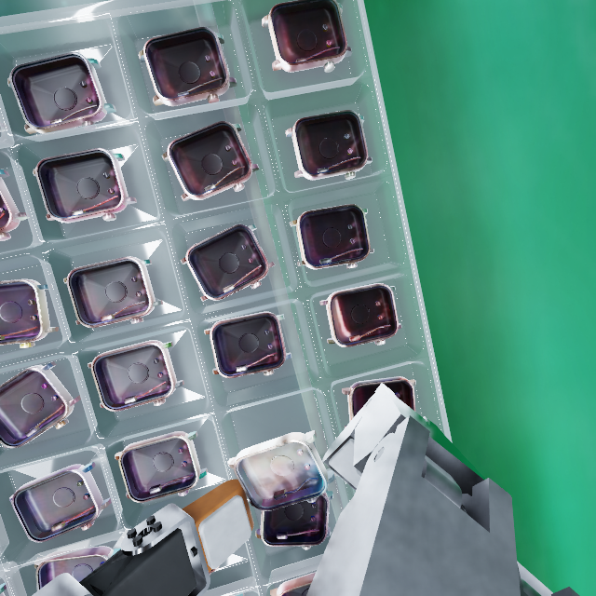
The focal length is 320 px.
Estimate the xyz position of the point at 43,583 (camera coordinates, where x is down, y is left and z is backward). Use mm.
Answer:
(176, 157, -195)

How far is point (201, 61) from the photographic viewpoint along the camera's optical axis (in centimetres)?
19.2

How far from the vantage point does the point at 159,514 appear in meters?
0.152

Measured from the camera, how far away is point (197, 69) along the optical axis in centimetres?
19.2

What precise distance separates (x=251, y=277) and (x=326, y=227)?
58 mm

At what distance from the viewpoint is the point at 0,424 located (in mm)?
190

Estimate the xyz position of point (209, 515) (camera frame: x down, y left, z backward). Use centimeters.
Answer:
(10.5, 4.2, -15.2)

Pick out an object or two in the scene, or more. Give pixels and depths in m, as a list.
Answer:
- watch case [286,480]: 0.174 m

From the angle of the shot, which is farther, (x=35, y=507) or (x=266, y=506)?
(x=35, y=507)

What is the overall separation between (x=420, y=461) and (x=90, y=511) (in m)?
0.223

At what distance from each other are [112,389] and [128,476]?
2.15 inches

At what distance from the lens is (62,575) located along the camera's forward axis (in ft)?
0.407

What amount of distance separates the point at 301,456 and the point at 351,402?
0.172 feet

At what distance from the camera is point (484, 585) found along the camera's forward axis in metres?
0.061

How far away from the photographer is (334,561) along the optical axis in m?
0.068

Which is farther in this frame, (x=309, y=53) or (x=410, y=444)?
(x=309, y=53)

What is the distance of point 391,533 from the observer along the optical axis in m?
0.061

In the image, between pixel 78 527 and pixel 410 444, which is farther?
pixel 78 527
